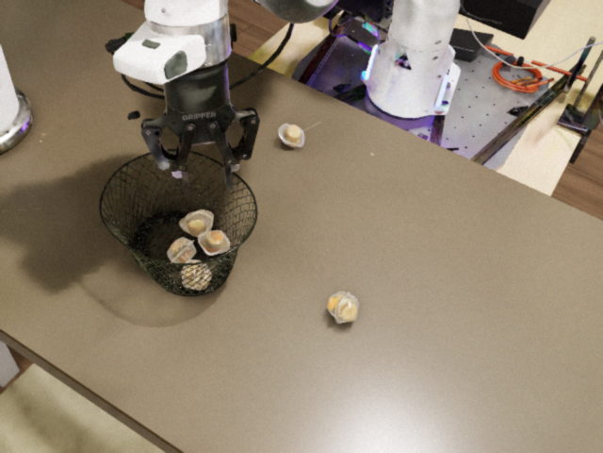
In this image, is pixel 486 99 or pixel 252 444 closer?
pixel 252 444

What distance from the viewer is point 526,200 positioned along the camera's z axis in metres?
1.028

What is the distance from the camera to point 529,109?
1.315m

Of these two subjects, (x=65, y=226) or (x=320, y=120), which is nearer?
(x=65, y=226)

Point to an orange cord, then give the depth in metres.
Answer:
[495,73], 1.393 metres

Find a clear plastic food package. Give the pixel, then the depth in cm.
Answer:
(180, 245), 86.5 cm

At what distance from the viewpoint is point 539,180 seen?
1.233 metres

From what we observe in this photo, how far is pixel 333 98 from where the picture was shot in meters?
1.144

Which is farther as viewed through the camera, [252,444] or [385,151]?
[385,151]

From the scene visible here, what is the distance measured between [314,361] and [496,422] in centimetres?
23.2

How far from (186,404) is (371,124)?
1.894 ft

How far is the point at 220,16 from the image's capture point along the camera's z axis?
26.63 inches

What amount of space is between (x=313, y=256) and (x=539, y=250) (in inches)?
13.42

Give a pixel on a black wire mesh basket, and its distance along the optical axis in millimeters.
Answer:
(144, 269), 845 millimeters

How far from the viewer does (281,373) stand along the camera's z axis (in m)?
0.802

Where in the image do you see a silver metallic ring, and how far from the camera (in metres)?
[19,134], 1.000 metres

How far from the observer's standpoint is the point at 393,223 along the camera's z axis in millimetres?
973

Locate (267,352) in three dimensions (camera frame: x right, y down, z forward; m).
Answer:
(-0.043, 0.159, 0.819)

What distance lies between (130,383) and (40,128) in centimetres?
47.8

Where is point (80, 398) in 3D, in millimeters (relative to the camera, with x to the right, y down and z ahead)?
(-363, 282, 1062)

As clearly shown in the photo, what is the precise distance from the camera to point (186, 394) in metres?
0.774
